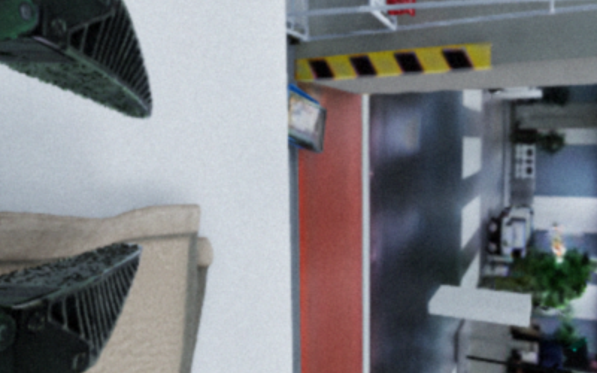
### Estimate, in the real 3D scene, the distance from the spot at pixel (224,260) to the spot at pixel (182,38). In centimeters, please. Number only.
14.3

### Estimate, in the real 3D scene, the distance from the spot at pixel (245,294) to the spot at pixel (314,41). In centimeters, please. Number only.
182.3

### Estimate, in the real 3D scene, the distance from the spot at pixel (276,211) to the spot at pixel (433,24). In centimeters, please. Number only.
153.3

